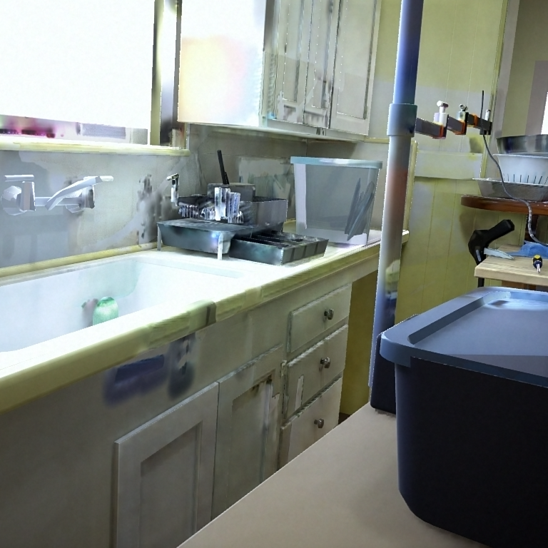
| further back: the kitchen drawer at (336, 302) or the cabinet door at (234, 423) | The kitchen drawer. |
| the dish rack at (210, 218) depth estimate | 1.7 meters. |
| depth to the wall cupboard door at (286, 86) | 1.7 meters. |
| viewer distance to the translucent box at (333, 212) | 1.9 meters. |
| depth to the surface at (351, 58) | 2.1 meters. |
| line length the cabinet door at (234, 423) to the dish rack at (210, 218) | 0.6 meters. |
